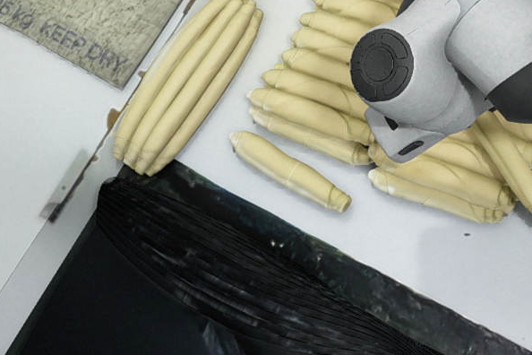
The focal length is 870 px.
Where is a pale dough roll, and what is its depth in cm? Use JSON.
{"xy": [483, 189], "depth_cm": 107.7}
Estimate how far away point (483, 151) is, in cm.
109.4
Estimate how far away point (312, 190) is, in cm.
116.4
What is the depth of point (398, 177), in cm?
113.3
